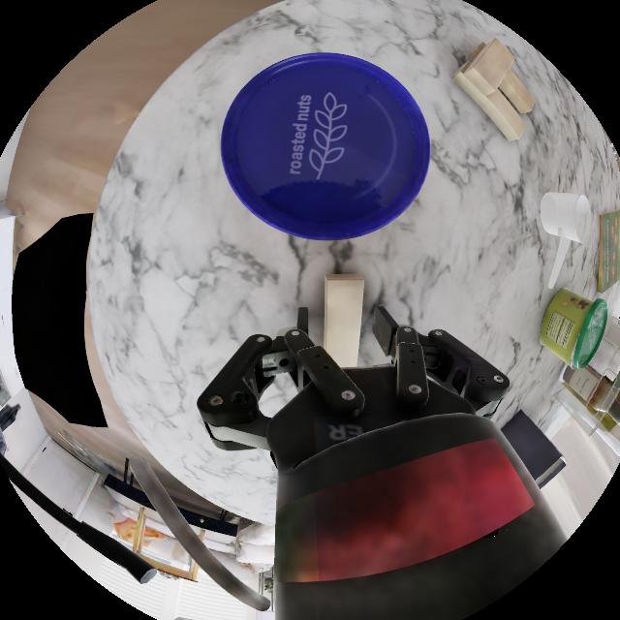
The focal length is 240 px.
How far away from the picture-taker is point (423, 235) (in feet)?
0.52

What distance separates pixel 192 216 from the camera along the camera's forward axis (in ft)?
0.48

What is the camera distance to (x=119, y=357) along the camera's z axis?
18.8 centimetres

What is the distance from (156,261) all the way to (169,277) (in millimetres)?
17

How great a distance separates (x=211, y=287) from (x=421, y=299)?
0.16 meters

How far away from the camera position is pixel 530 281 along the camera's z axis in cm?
17.3

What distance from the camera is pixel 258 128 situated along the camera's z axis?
7.5 cm

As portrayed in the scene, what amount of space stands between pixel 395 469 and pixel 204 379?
0.663 ft

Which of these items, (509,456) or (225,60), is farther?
(225,60)

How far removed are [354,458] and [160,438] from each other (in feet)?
1.04

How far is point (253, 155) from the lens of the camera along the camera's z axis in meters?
0.08

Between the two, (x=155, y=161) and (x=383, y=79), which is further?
(x=155, y=161)

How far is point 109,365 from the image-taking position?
19.2 cm

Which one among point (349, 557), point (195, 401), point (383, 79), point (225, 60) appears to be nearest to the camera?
point (349, 557)

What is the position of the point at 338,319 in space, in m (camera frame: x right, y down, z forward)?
(0.020, 0.006, 0.163)

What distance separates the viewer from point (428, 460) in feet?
0.11

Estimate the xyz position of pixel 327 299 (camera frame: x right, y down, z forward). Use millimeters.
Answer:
(12, -7, 157)
